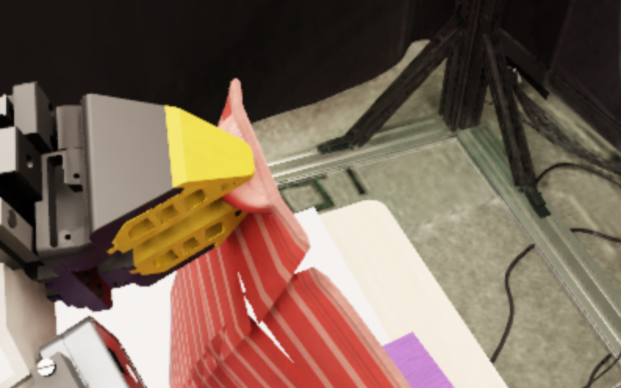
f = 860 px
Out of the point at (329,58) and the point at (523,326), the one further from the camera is the point at (329,58).
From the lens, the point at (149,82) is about 200 cm away.
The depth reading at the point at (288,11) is 203 cm.
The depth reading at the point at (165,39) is 195 cm.
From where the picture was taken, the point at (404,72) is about 206 cm away.
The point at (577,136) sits 221 cm from the camera.
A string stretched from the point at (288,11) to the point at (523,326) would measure 89 cm.
